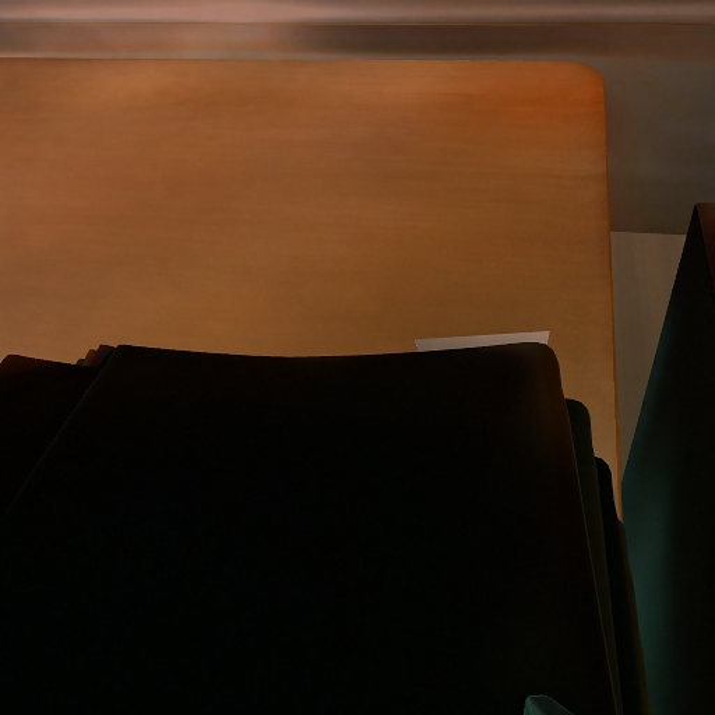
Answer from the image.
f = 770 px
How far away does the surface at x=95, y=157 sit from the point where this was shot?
53.0 cm

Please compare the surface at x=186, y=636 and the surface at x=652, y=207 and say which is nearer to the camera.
the surface at x=186, y=636

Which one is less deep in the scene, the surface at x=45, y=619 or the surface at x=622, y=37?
the surface at x=45, y=619

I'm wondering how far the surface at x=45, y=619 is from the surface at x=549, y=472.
12.2 cm

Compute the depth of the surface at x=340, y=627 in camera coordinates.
16.8 cm

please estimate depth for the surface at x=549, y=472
17.9 cm

